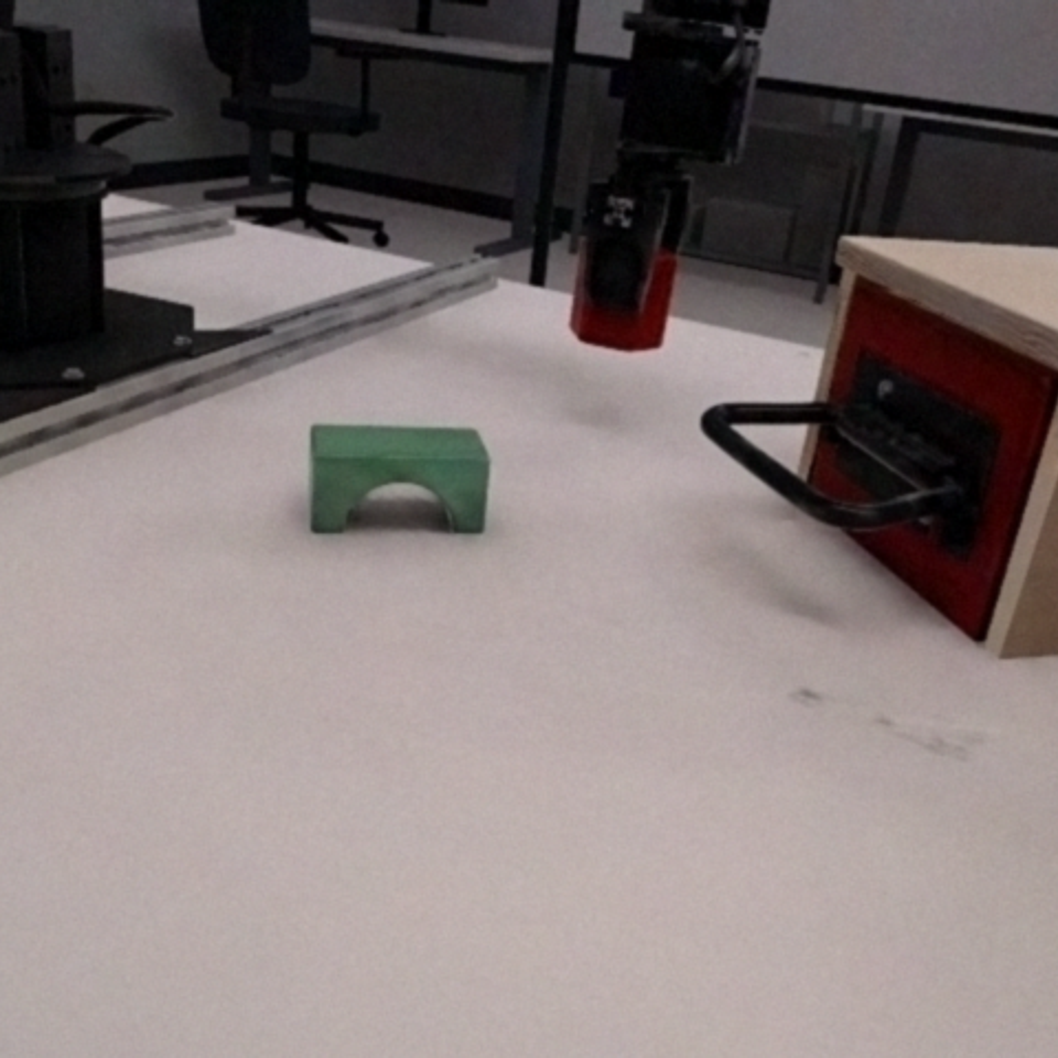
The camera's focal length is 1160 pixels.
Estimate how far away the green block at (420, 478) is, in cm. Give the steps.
Physical size ≈ 6.1 cm
Endpoints: (308, 478), (488, 478)
Size in pixels = 488 − 308 = 180 px
Distance = focal length × physical size ÷ size in pixels = 1160 × 6.1 ÷ 180 = 39.3 cm
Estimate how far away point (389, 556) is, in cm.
38.9
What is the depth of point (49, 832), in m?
0.250
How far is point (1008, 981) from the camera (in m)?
0.240
